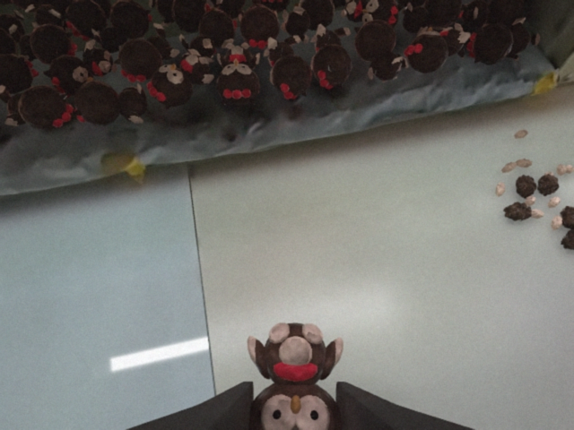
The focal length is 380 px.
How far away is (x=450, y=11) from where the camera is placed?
23.1 centimetres

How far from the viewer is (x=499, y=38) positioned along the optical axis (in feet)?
0.719

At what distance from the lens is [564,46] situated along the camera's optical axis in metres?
0.223

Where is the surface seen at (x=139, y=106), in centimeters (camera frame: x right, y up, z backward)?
(-8.0, 5.9, -20.7)

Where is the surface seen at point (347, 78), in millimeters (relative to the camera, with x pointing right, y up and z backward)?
(35, 80, -224)

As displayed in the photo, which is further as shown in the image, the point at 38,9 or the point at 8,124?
the point at 38,9

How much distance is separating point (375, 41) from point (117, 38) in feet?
0.498

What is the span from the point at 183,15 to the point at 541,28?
0.722ft

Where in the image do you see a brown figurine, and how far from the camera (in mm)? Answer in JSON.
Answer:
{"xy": [296, 379], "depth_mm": 93}

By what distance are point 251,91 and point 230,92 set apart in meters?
0.012

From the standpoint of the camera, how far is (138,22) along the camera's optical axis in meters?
0.230

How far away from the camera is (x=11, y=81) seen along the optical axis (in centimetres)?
21.3

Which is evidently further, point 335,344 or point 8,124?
point 8,124

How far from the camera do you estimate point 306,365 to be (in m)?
0.093

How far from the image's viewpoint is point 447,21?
0.772ft

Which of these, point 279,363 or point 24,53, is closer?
point 279,363

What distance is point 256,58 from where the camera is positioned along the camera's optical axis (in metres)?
0.221

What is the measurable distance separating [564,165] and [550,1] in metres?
0.100
